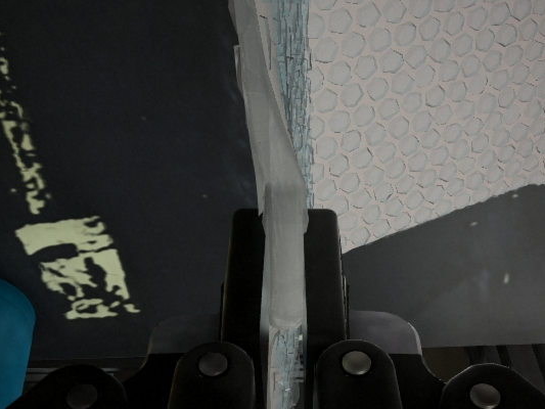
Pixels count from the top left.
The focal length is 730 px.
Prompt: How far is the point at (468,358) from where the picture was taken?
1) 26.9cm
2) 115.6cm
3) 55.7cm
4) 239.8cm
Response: 3)

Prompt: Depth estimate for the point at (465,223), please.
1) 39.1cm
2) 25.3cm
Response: 1)

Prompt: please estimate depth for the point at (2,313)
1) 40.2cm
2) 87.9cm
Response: 1)

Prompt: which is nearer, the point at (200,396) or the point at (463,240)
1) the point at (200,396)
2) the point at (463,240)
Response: 1)

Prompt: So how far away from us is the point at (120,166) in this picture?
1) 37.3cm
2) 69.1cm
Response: 1)

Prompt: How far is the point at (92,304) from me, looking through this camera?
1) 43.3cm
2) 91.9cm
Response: 1)

